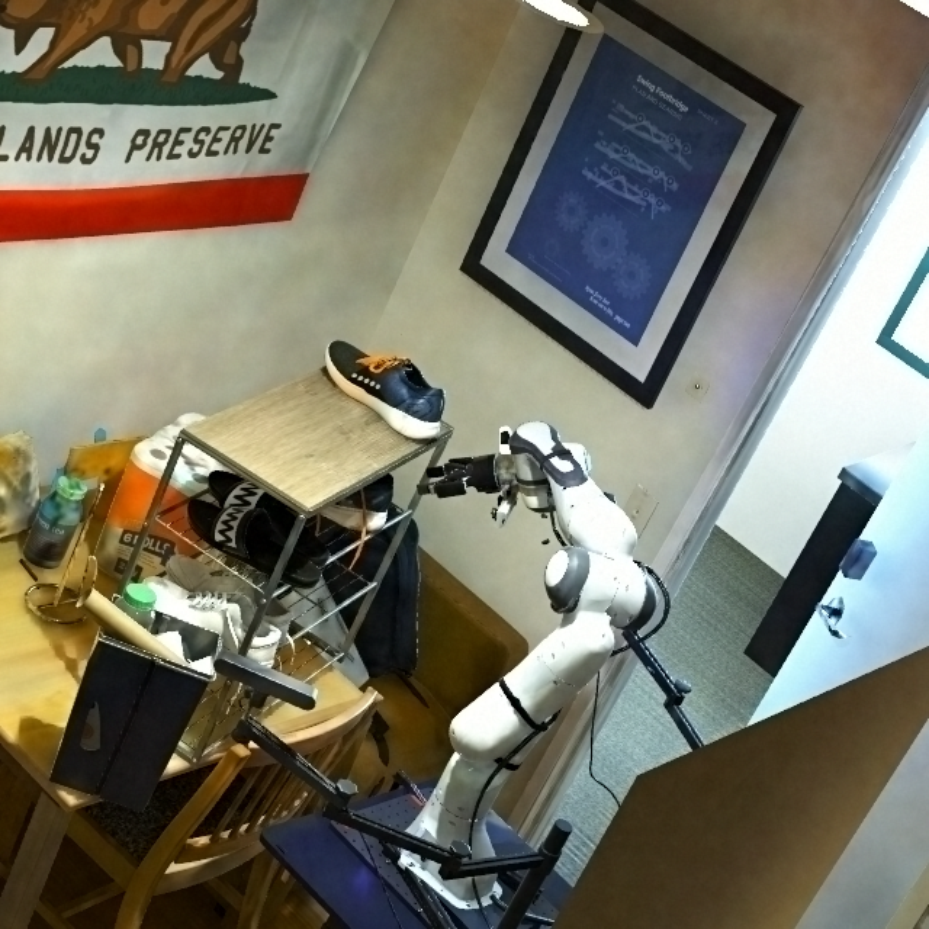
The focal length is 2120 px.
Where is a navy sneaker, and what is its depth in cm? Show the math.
Location: (389, 385)
Edge pixels: (369, 407), (406, 358)
Size in pixels = √((406 − 369)² + (407 − 358)²) = 61 px
True size ≈ 12.6 cm
Depth = focal length × true size ÷ size in pixels = 2120 × 12.6 ÷ 61 = 437.9 cm
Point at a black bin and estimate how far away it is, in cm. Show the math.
Location: (141, 719)
Edge pixels: (104, 799), (170, 615)
Size in pixels = √((170 − 104)² + (799 − 615)²) = 195 px
True size ≈ 37.0 cm
Depth = focal length × true size ÷ size in pixels = 2120 × 37.0 ÷ 195 = 402.3 cm
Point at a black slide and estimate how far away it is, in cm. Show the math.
Location: (235, 529)
Edge pixels: (223, 552), (245, 508)
Size in pixels = √((245 − 223)² + (552 − 508)²) = 49 px
True size ≈ 9.9 cm
Depth = focal length × true size ÷ size in pixels = 2120 × 9.9 ÷ 49 = 428.3 cm
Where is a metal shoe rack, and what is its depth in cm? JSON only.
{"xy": [318, 424], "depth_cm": 419.4}
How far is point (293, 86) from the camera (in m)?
4.604
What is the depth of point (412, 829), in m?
4.038
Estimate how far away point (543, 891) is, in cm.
418.0
